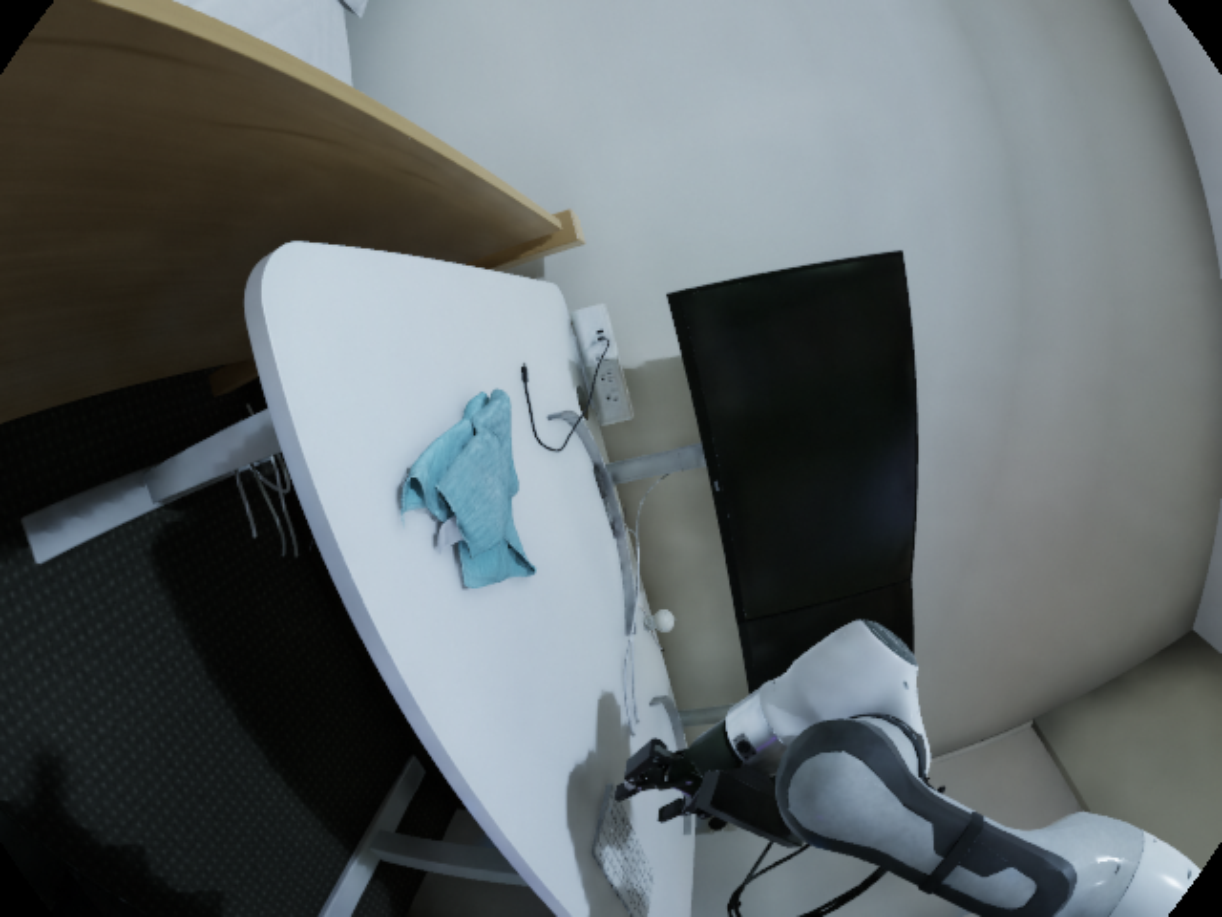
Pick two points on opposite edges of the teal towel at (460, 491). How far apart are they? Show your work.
Actual size ≈ 12.8 cm
Endpoints: (451, 428), (475, 588)
Size in pixels = √((475 - 451)² + (588 - 428)²) = 162 px
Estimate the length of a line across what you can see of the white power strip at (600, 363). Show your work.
Actual size ≈ 21.8 cm
Endpoints: (586, 307), (615, 422)
Size in pixels = √((615 - 586)² + (422 - 307)²) = 119 px
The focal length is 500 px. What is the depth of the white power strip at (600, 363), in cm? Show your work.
Depth = focal length × actual size / size in pixels = 500 × 21.8 / 119 = 91.6 cm
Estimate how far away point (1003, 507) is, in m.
0.904
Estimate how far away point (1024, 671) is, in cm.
100.8
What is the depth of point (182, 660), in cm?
73.2
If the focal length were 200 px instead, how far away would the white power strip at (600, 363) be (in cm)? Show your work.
Depth = focal length × actual size / size in pixels = 200 × 21.8 / 119 = 36.6 cm
